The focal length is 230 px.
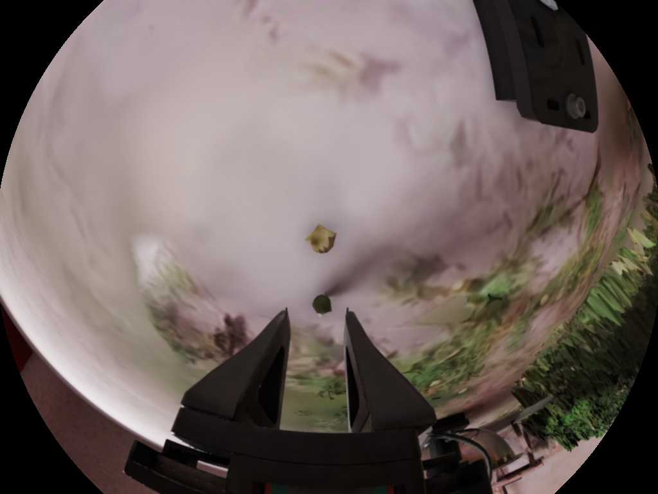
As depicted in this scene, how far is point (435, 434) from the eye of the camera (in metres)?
0.259

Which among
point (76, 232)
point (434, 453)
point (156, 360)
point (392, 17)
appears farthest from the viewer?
point (434, 453)

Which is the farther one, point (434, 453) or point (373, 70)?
point (434, 453)

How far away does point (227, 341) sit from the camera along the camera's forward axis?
0.161 m

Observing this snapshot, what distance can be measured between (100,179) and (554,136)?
0.957ft

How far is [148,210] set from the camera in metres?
0.107

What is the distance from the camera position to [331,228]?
4.48 inches

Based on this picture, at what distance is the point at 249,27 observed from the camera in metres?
0.064

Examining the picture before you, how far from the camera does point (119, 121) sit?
78 millimetres

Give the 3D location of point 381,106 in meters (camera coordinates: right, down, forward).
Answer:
(0.023, -0.061, 0.085)

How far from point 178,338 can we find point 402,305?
0.190 m

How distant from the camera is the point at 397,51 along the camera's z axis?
0.071 m

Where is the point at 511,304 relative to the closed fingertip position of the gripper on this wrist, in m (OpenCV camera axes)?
(0.160, 0.008, 0.023)

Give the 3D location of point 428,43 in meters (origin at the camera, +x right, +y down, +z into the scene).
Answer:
(0.045, -0.091, 0.068)

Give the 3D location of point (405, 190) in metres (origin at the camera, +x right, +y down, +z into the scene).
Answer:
(0.036, -0.027, 0.104)

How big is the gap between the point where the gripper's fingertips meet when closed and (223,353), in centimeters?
11.1

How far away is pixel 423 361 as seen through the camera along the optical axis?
0.581 ft

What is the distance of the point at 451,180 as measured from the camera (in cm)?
10.1

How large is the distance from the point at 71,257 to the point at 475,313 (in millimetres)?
373

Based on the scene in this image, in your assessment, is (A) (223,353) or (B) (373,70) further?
(A) (223,353)

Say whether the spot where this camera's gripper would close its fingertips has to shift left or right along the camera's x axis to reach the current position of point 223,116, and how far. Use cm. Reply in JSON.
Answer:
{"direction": "left", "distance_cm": 4.1}

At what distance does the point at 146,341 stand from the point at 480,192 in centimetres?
31.1

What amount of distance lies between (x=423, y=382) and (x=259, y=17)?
12.16 inches

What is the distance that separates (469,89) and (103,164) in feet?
0.696

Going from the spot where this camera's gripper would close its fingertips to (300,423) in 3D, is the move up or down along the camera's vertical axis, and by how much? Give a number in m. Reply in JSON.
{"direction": "down", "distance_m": 0.215}

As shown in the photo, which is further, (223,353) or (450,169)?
(223,353)

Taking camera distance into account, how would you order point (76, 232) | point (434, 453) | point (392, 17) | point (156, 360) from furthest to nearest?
point (434, 453), point (156, 360), point (76, 232), point (392, 17)
